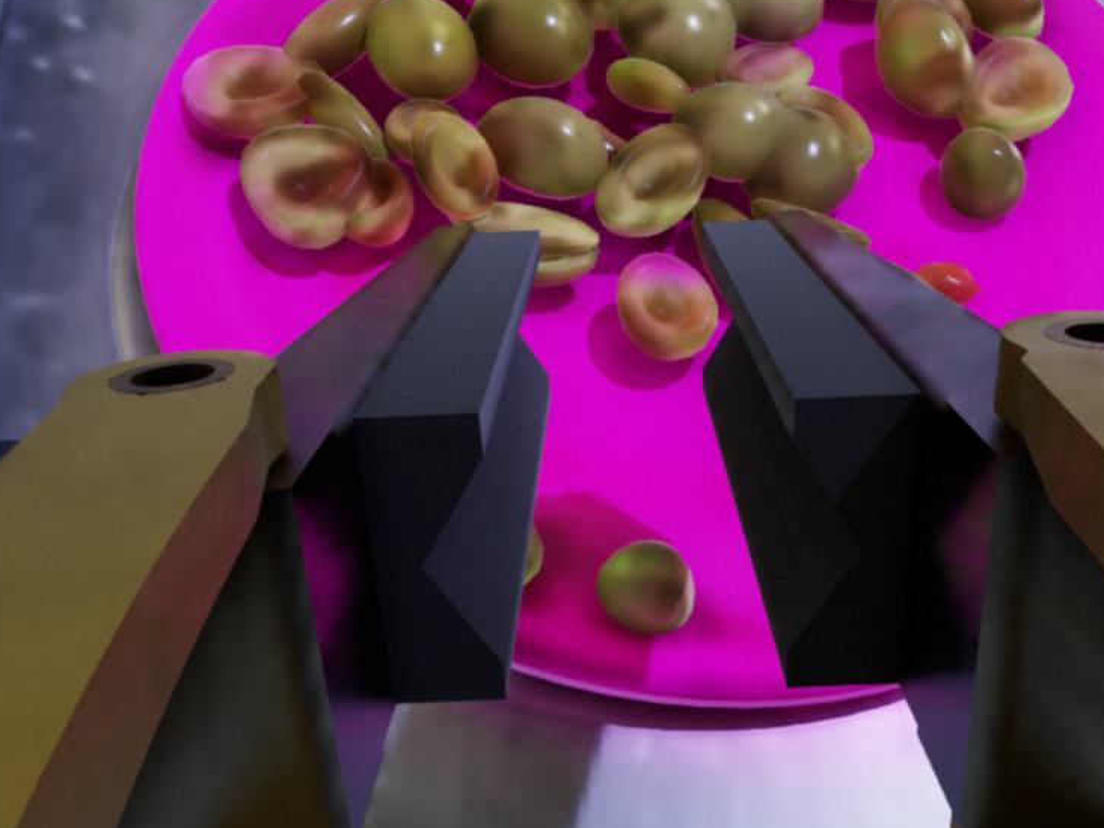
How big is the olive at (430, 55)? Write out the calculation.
True size ≈ 2.0 cm
Endpoints: (378, 3), (465, 90)
Size in pixels = √((465 − 378)² + (90 − 3)²) = 123 px
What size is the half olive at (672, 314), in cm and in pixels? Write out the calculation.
True size ≈ 1.7 cm
Endpoints: (625, 267), (704, 346)
Size in pixels = √((704 − 625)² + (346 − 267)²) = 112 px
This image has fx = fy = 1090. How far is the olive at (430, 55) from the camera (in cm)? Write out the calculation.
Distance from the camera = focal length × true size ÷ size in pixels = 1090 × 2.0 ÷ 123 = 17.7 cm
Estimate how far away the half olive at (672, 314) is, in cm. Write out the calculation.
Distance from the camera = focal length × true size ÷ size in pixels = 1090 × 1.7 ÷ 112 = 16.5 cm
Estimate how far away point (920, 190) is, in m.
0.19
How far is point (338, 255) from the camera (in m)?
0.17
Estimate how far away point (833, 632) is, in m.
0.07
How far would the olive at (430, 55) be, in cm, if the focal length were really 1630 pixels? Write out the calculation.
Distance from the camera = focal length × true size ÷ size in pixels = 1630 × 2.0 ÷ 123 = 26.5 cm
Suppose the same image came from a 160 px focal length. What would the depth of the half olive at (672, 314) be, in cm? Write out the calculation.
Distance from the camera = focal length × true size ÷ size in pixels = 160 × 1.7 ÷ 112 = 2.4 cm
